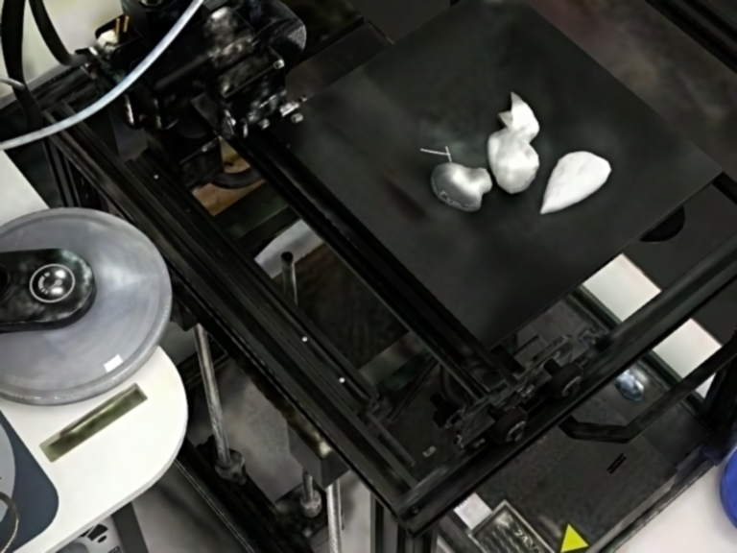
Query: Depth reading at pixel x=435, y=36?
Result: 1067 millimetres
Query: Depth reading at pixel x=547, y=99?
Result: 1036 millimetres
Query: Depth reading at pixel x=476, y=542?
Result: 1232 millimetres
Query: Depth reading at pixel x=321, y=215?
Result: 886 millimetres
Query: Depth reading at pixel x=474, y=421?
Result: 837 millimetres
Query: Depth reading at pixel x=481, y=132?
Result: 1020 millimetres
